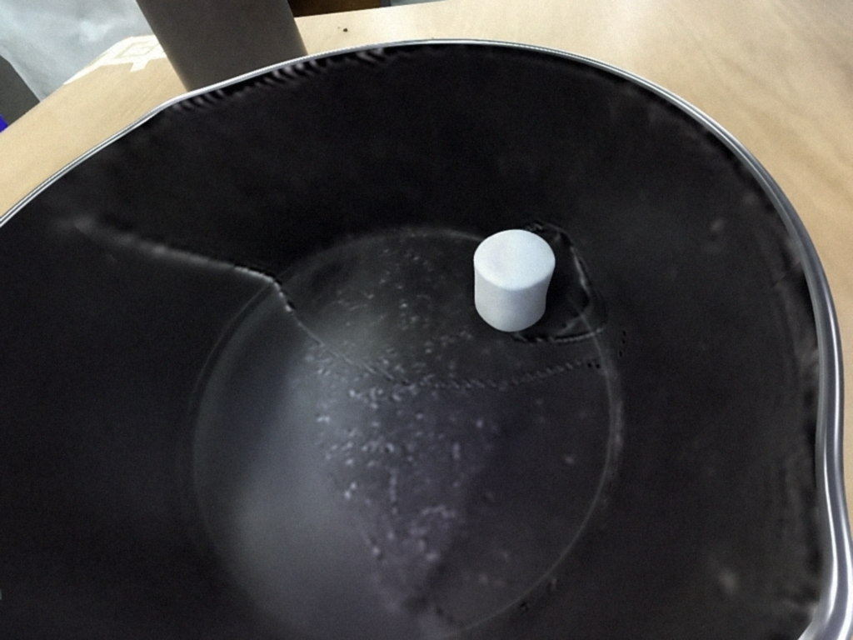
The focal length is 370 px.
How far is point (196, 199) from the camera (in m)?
0.13
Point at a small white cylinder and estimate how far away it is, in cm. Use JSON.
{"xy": [507, 296], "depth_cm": 12.1}
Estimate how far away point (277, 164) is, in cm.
14.0
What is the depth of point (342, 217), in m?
0.17
